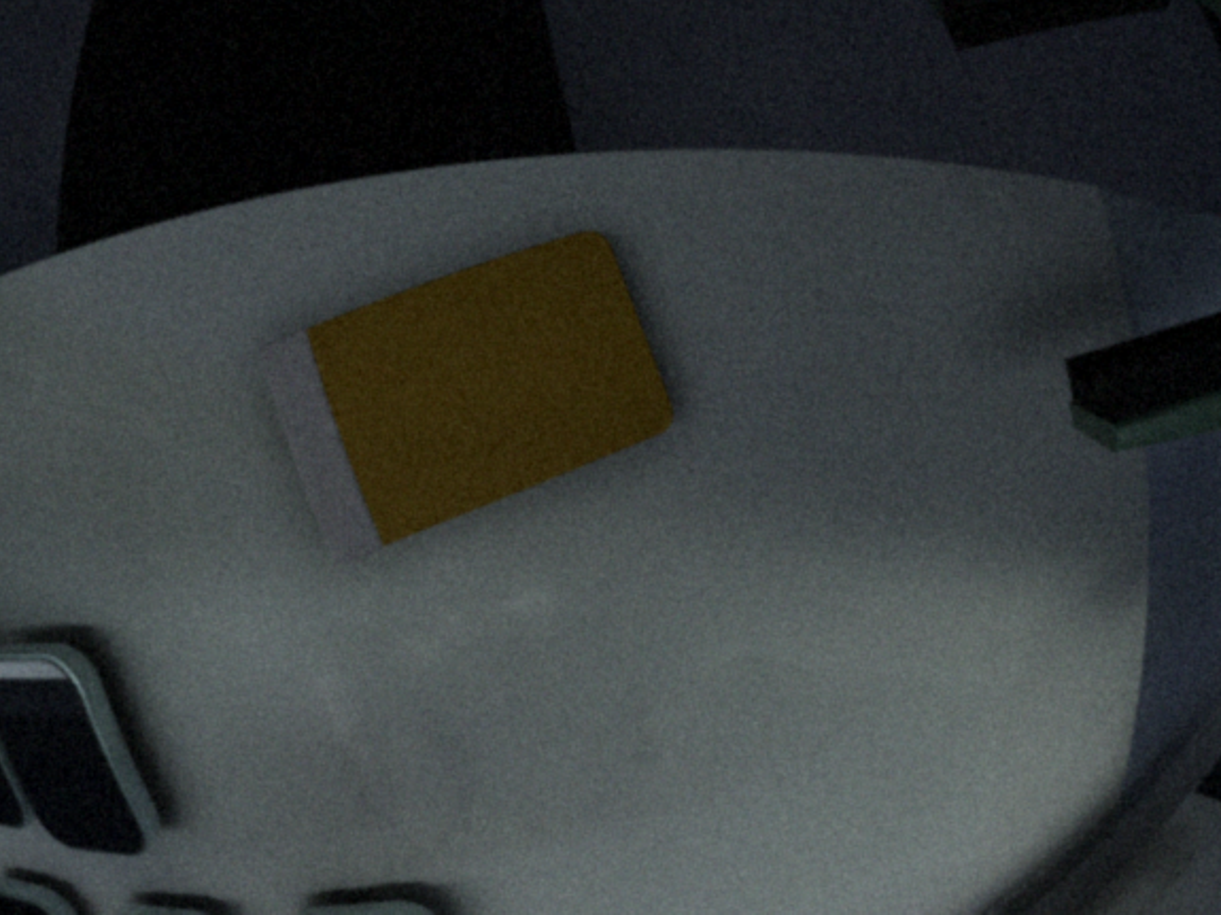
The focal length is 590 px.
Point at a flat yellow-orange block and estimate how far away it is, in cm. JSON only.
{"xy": [483, 391], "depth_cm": 9.7}
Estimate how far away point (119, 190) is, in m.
0.372
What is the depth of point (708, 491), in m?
0.113
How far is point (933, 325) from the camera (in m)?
0.132
